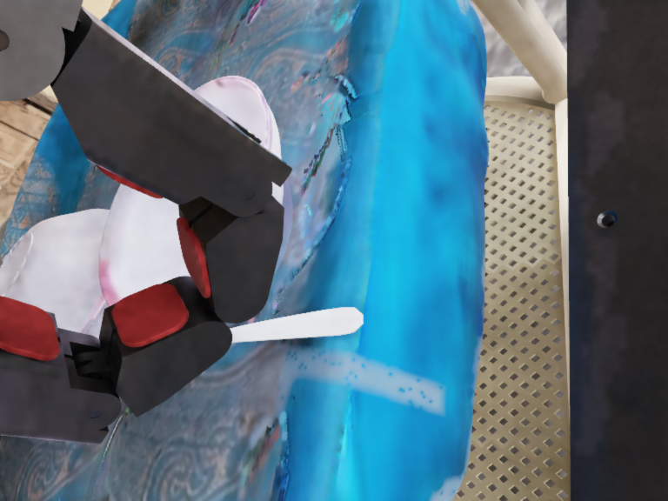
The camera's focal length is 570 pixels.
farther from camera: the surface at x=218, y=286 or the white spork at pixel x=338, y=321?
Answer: The white spork at pixel x=338, y=321 is deeper.
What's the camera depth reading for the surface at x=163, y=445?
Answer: Estimated at 0.344 m.
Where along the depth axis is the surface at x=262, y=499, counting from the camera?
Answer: That's 0.270 m.
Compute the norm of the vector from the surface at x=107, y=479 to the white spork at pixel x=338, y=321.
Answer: Roughly 0.207 m.
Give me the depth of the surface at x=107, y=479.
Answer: About 0.369 m from the camera.
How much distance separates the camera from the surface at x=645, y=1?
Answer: Roughly 0.330 m.
